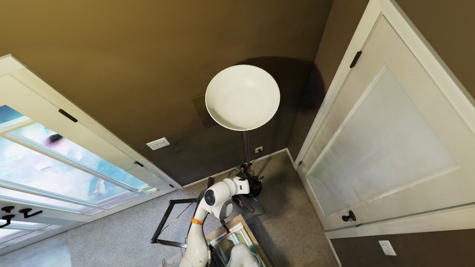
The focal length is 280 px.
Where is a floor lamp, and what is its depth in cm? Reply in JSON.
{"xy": [247, 100], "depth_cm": 113.4}
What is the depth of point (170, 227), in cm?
263.6
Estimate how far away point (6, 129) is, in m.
1.107
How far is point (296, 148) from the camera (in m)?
2.450
